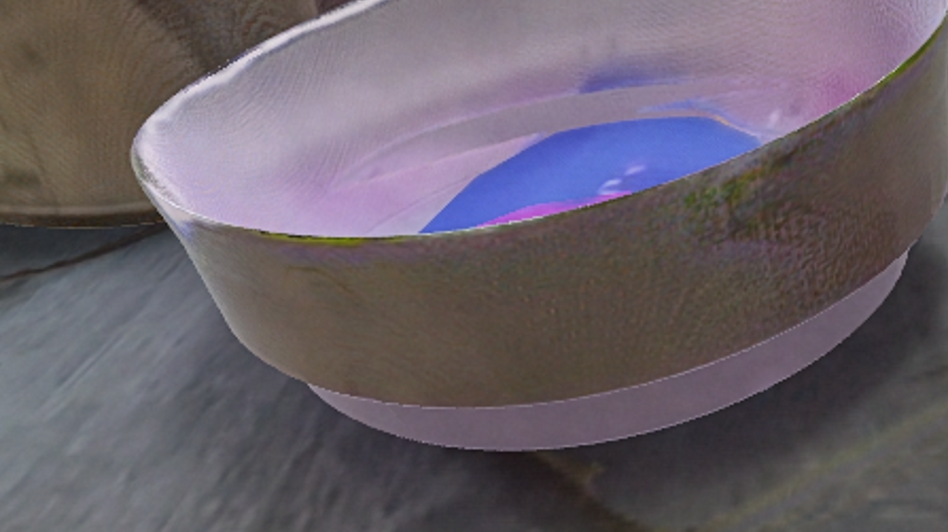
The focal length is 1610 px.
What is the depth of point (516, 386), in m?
0.17
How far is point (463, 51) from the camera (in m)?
0.26
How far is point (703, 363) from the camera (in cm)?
17.2
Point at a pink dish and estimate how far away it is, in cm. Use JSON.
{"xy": [669, 7], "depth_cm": 24.8}
